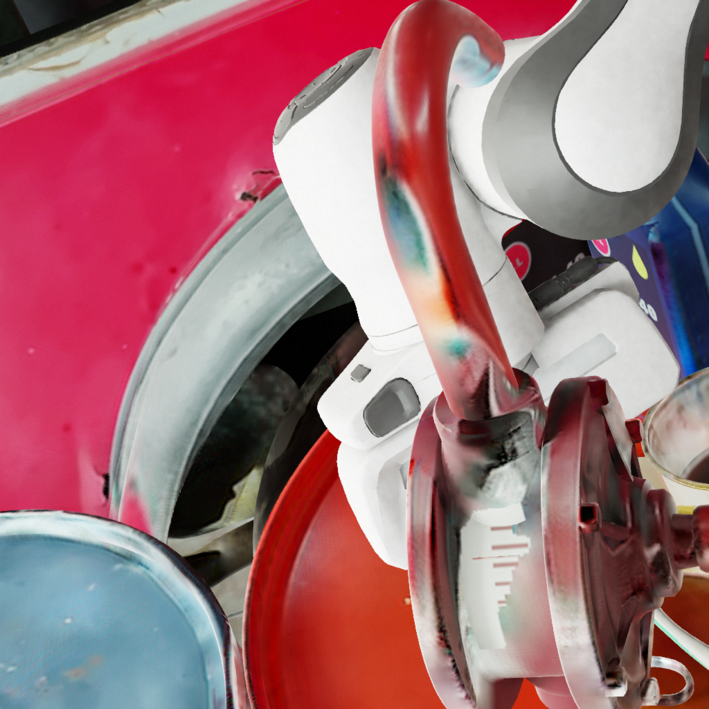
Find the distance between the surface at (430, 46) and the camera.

50.7 centimeters

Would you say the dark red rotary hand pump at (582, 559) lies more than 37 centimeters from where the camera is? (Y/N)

Y

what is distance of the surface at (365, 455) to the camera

76.7 centimeters

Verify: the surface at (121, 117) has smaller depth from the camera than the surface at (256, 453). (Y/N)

Y

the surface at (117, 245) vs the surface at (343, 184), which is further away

the surface at (117, 245)

